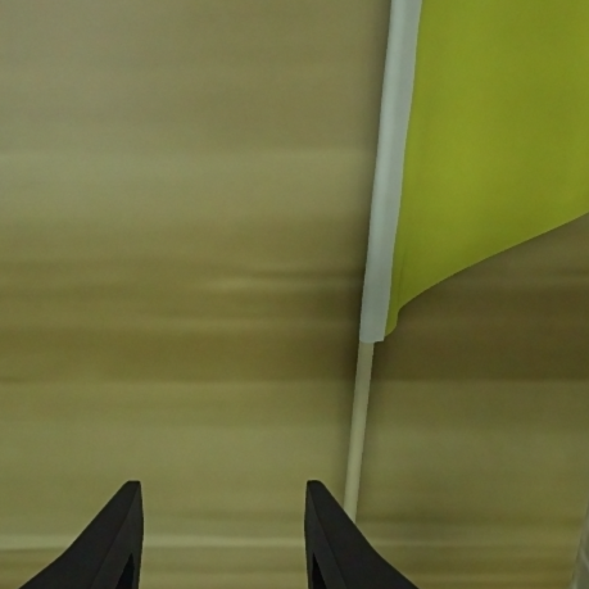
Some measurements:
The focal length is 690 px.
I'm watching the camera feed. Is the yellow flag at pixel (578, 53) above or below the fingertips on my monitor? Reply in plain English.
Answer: In the picture, the yellow flag at pixel (578, 53) is above the fingertips.
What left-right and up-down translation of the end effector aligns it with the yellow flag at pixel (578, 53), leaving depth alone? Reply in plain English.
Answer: Relative to where the gripper currently aims, the yellow flag lies 11.2cm right and 7.9cm up.
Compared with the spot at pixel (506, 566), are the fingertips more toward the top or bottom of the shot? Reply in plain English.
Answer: The fingertips are closer to the top edge than the spot at pixel (506, 566).
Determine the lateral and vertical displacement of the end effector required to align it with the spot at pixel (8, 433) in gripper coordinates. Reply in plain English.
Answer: To line the gripper up with the spot at pixel (8, 433) in its own frame, it should move 8.9cm left and 6.8cm down.
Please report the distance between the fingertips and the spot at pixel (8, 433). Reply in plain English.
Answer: The spot at pixel (8, 433) is located 15.6cm from the end effector's fingertips.
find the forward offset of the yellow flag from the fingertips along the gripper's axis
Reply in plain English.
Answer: Projected onto the approach axis, the distance from the fingertips to the yellow flag comes to 11.3cm.
